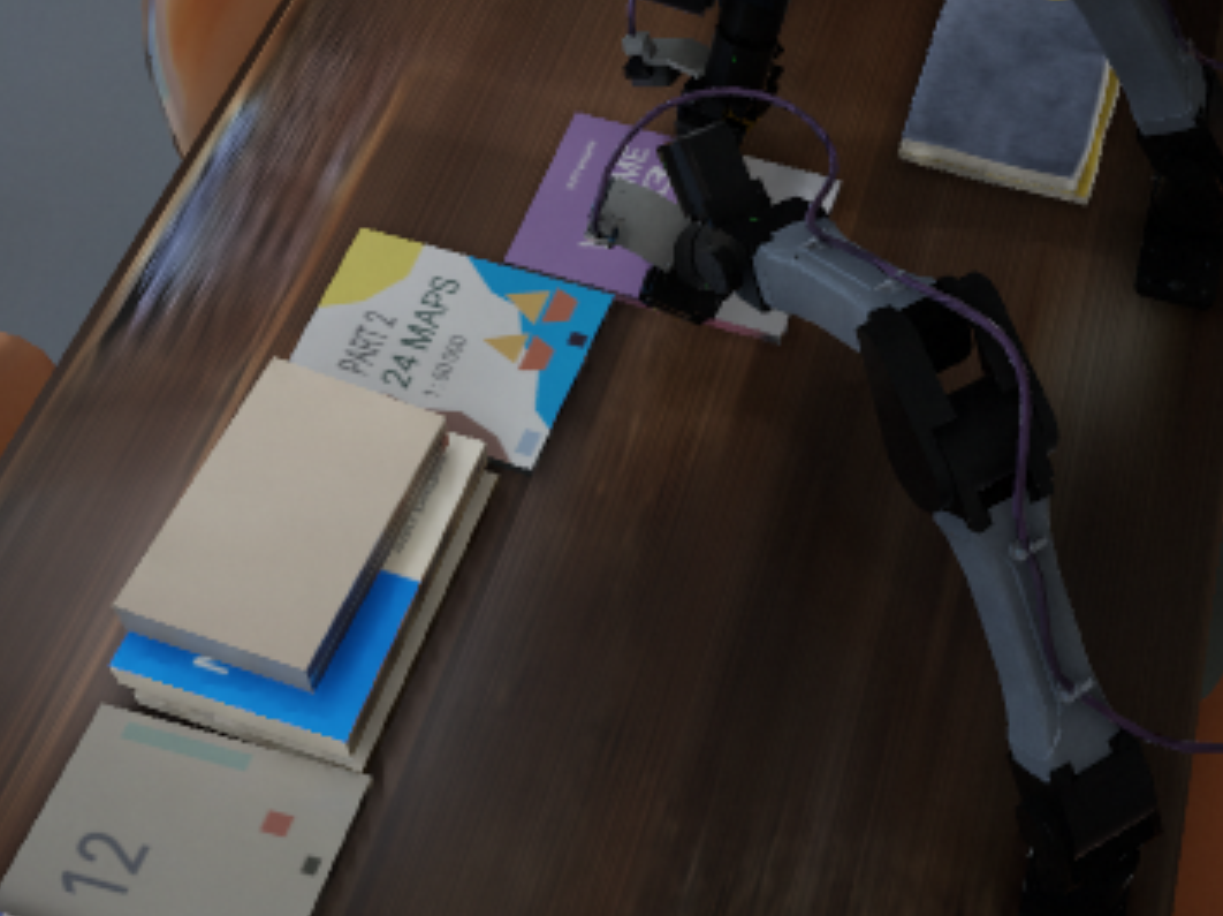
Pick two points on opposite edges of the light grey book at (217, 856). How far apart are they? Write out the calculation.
Physical size ~ 21.6 cm
Edge pixels: (45, 807), (327, 888)
Size in the image = sqrt((327 - 45)**2 + (888 - 807)**2) = 293 px
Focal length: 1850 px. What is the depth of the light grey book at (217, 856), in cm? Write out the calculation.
Depth = focal length * physical size / size in the image = 1850 * 21.6 / 293 = 136.4 cm
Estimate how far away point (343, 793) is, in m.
1.329
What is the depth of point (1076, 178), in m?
1.696
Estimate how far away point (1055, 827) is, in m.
1.200
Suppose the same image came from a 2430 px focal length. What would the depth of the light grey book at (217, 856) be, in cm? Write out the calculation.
Depth = focal length * physical size / size in the image = 2430 * 21.6 / 293 = 179.1 cm
